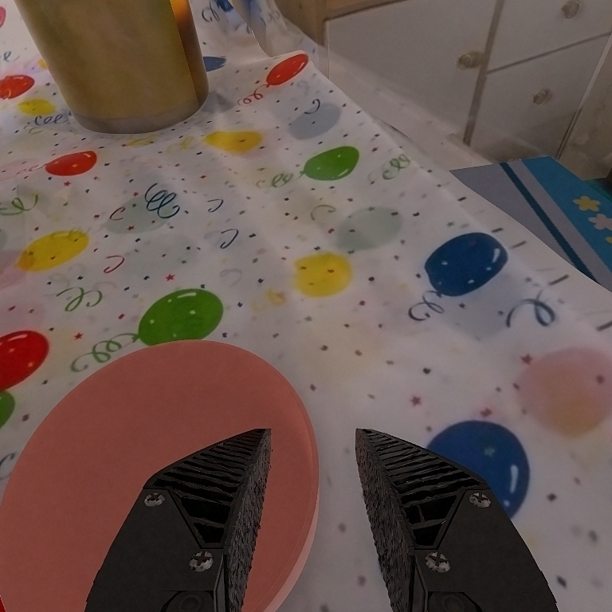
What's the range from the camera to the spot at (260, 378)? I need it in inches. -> 7.0 inches
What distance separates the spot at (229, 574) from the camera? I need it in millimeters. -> 86 millimeters
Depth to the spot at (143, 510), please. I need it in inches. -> 3.8 inches
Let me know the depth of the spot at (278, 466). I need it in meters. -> 0.190 meters
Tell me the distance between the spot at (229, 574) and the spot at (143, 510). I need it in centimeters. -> 2.6 centimeters
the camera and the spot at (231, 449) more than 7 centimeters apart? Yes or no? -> Yes
